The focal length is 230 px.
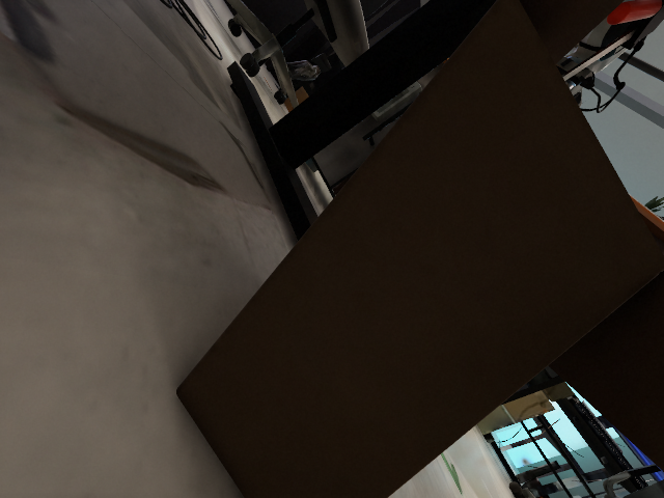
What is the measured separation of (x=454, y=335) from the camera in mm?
86

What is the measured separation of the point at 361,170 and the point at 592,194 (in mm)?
77

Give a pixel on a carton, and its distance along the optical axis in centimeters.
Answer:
(374,307), 8.9 centimeters

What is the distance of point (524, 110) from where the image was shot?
7.5cm

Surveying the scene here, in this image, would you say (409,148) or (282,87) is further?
(282,87)

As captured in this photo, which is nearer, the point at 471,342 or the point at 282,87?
the point at 471,342

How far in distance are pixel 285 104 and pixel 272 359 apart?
240.5 centimetres

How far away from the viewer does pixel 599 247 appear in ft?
0.253

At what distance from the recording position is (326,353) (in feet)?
0.307

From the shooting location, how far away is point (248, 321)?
0.316 feet

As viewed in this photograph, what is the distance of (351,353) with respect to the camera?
92 millimetres

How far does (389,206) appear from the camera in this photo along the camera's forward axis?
8.4 cm

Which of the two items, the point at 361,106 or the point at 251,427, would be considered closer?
the point at 251,427

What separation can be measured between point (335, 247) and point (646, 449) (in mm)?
135

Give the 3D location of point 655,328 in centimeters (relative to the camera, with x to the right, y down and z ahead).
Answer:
(11.1, 2.7, 7.8)

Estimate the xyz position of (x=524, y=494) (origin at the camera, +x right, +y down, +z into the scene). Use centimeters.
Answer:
(106.1, 135.3, 124.7)

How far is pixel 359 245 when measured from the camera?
0.285 ft

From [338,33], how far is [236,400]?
1442 millimetres
